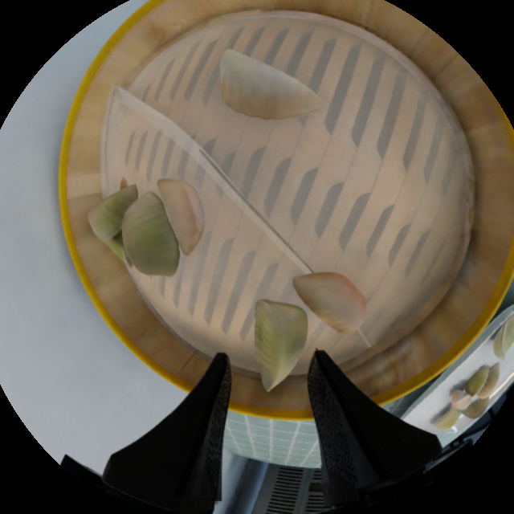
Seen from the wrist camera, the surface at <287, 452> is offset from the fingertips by 2 inches right.
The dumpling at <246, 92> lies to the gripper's left.
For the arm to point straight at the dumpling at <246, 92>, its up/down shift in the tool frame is 5 inches up.
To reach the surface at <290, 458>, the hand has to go right.
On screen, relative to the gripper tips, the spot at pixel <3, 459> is lower.
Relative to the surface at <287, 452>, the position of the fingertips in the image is higher.
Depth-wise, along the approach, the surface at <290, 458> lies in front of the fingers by 2 inches.
